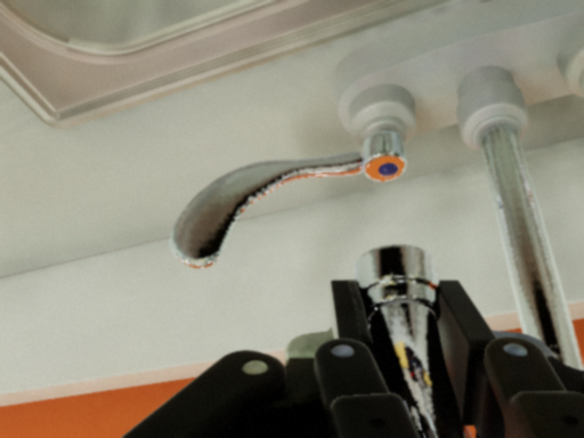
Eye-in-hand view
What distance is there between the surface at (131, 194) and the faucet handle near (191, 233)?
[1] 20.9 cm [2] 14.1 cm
2
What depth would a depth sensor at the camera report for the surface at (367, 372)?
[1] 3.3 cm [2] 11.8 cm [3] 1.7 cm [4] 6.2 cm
2
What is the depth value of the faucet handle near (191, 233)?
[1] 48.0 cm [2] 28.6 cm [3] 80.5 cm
2
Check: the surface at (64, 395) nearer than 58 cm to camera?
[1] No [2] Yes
2
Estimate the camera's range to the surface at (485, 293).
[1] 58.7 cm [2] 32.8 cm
2
